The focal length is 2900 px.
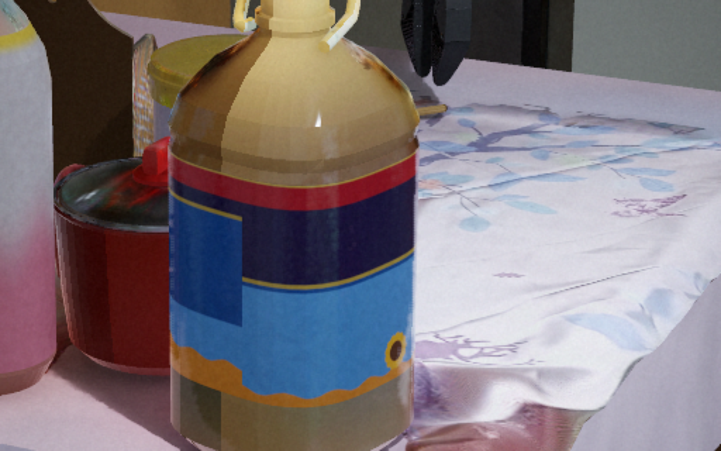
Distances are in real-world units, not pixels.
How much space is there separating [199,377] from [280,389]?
0.07 m

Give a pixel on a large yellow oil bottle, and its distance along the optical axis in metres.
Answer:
[318, 299], 1.910 metres

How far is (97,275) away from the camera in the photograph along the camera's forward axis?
2093 mm

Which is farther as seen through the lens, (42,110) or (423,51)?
(423,51)

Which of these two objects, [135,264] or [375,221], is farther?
[135,264]

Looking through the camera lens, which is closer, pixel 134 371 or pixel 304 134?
pixel 304 134

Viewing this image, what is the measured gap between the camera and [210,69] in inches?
75.81

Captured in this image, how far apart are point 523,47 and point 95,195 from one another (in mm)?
1006

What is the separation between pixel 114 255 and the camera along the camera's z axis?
2.08 metres

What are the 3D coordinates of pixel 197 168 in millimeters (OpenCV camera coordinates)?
(-108, -38, 1917)

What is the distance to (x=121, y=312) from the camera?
209.6 centimetres

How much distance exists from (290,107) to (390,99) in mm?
78

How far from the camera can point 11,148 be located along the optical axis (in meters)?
2.02

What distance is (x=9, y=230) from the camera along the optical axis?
2037 millimetres

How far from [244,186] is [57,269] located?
398mm

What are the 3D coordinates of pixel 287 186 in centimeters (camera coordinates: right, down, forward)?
(-4.7, -2.5, 188.1)

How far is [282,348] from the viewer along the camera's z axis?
6.304 ft

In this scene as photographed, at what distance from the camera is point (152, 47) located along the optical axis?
2467 millimetres
